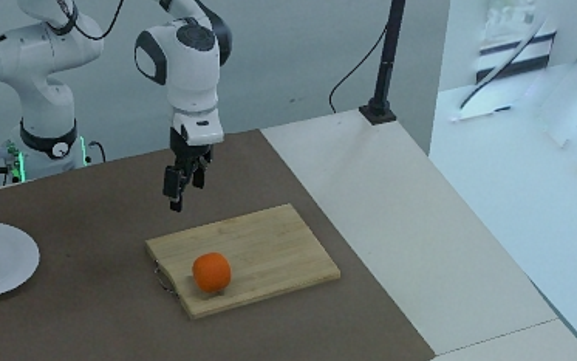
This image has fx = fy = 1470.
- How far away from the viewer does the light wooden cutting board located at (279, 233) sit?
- 3.01 m
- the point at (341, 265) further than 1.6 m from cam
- yes
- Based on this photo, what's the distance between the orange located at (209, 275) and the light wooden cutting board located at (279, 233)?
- 0.25 m
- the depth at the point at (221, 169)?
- 3.20 m
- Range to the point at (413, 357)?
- 2.77 m
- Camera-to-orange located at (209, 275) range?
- 2.80 m
